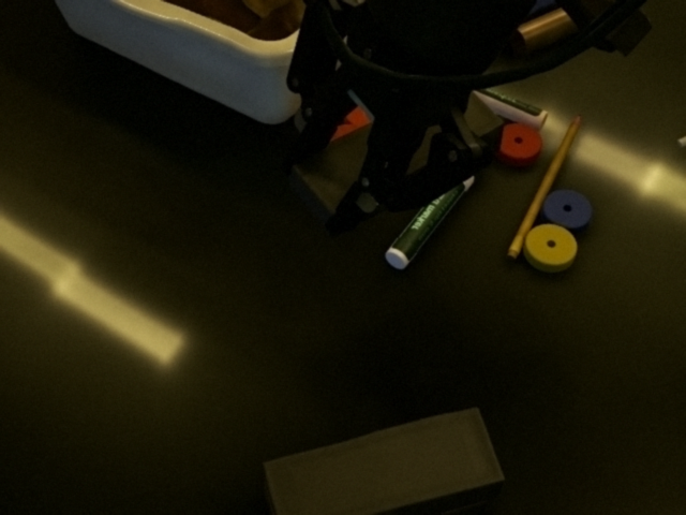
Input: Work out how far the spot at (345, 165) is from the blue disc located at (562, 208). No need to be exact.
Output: 0.21 m
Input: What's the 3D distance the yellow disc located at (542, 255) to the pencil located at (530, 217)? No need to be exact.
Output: 0.04 m
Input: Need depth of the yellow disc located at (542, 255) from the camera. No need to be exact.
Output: 0.69 m
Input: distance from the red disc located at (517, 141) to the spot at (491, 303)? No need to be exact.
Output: 0.15 m
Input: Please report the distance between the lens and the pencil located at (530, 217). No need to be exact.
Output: 0.72 m
